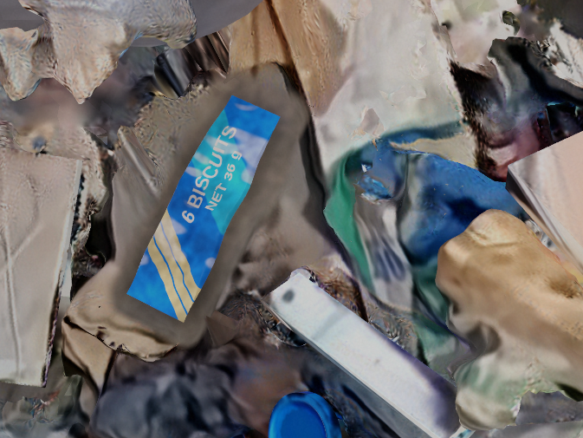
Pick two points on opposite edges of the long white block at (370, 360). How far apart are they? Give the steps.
True size: about 3.4 cm
Edge pixels: (356, 380), (388, 338)
Size in the image = sqrt((388 - 356)^2 + (380 - 338)^2) = 53 px
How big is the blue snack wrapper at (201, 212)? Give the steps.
True size: about 15.4 cm
Edge pixels: (155, 308), (253, 105)
Size in the image = sqrt((253 - 155)^2 + (308 - 105)^2) = 225 px
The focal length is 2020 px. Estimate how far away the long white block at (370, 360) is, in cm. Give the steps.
Distance = focal length * true size / size in the image = 2020 * 3.4 / 53 = 129.6 cm
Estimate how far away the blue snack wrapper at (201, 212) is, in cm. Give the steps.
Distance = focal length * true size / size in the image = 2020 * 15.4 / 225 = 138.3 cm
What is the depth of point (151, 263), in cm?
137.9
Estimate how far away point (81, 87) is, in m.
1.258
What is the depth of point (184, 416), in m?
1.369
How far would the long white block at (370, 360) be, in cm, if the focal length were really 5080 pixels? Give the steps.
Distance = focal length * true size / size in the image = 5080 * 3.4 / 53 = 325.9 cm
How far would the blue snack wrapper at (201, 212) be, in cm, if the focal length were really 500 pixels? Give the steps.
Distance = focal length * true size / size in the image = 500 * 15.4 / 225 = 34.2 cm
